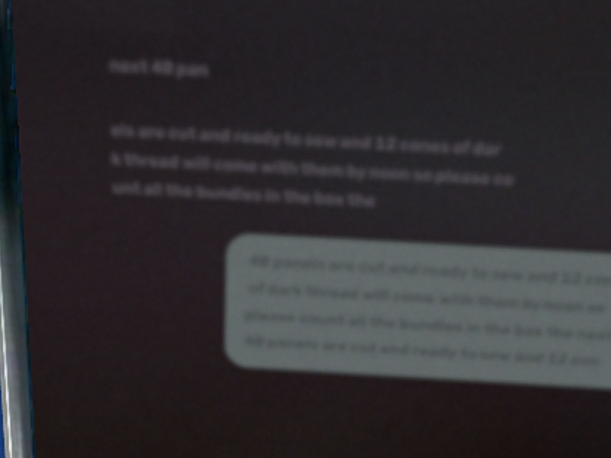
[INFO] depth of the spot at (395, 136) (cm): 8.6
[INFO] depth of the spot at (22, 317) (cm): 9.5
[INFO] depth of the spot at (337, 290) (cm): 9.1
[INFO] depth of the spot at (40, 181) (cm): 9.1
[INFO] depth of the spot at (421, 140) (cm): 8.6
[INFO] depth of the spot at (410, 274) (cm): 9.0
